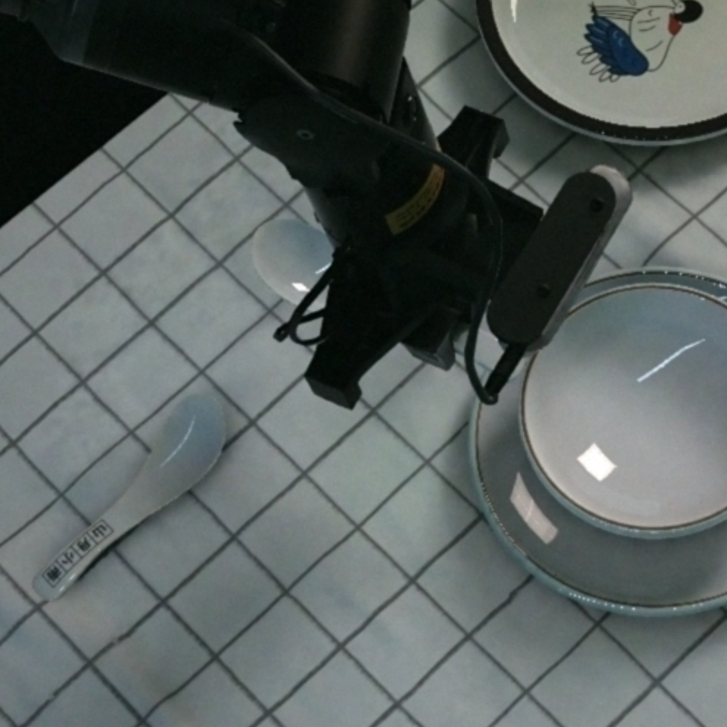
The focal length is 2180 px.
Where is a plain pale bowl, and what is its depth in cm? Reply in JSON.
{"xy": [698, 384], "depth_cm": 105.3}
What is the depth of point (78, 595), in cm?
106.7
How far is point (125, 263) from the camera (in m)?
1.131
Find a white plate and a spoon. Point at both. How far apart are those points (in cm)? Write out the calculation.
White plate: at (645, 19), depth ≈ 114.3 cm
Spoon: at (187, 464), depth ≈ 108.3 cm
Difference across the image ≈ 33.1 cm
Depth difference = 114.3 - 108.3 = 6.0 cm
Straight-line distance = sqrt(difference across the image^2 + depth difference^2) = sqrt(33.1^2 + 6.0^2) = 33.6 cm
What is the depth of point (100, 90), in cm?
166.7
